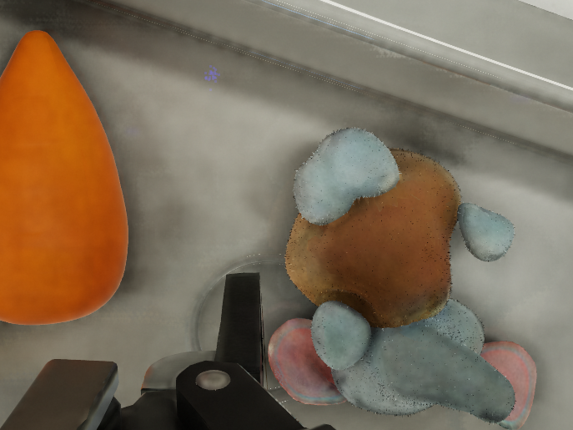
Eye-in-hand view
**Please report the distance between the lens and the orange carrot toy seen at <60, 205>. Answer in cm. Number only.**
18.0

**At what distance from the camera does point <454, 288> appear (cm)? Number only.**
23.2

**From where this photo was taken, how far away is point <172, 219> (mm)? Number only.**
214

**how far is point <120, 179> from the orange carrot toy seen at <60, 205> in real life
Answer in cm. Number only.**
3.1

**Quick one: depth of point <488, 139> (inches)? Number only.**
8.8

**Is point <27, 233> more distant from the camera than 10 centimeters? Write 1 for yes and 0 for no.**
1

